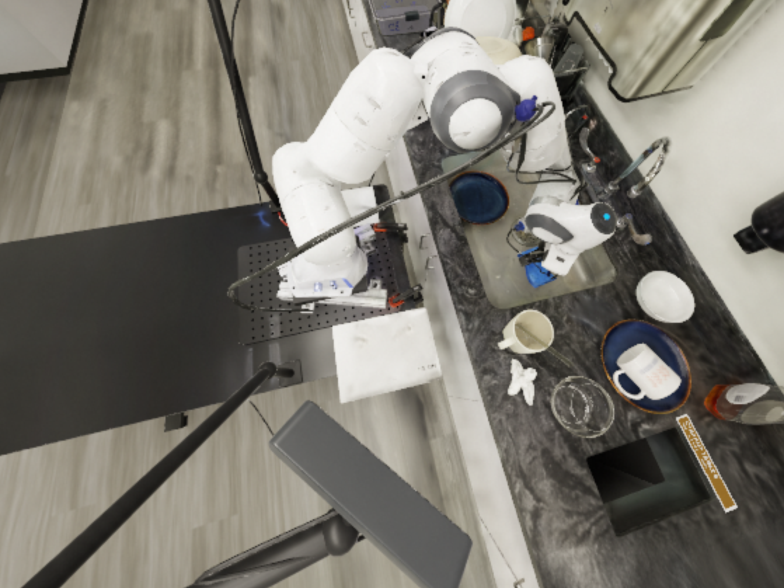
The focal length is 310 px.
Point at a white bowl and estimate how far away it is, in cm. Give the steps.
Pixel: (676, 306)
Endpoints: (636, 296), (692, 296)
Span in the image = 692 - 636 = 56 px
True span ≈ 15.0 cm
Distance from the camera = focal length * true span / span in the image = 310 * 15.0 / 56 = 83.0 cm
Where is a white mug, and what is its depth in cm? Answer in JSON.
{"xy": [651, 379], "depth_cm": 70.1}
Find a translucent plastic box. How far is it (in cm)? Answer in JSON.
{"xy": [389, 10], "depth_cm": 117.9}
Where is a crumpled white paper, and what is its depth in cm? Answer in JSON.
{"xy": [519, 381], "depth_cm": 72.8}
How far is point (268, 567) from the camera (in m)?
0.23
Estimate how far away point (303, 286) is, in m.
0.84
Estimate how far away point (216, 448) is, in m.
1.40
